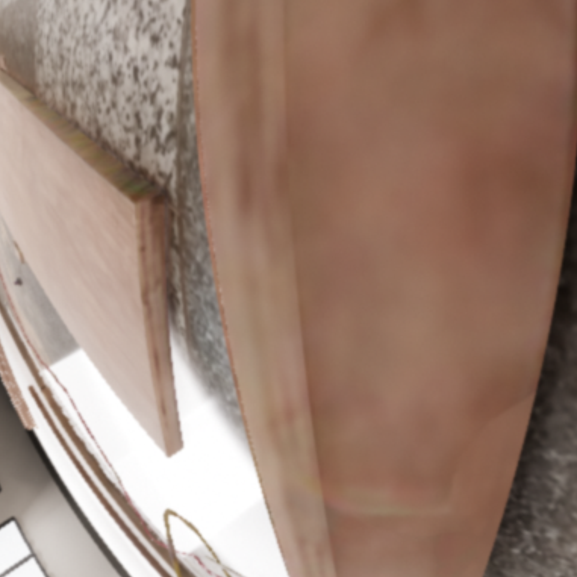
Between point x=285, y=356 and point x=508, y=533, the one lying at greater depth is point x=508, y=533.
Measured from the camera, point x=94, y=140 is 318 mm away.
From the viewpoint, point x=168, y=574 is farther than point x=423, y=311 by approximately 769 mm.
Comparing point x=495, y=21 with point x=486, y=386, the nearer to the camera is point x=495, y=21.
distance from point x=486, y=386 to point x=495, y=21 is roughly 92 mm
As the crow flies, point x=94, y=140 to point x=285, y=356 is 284 mm.
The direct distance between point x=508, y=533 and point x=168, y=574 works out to 978 mm.
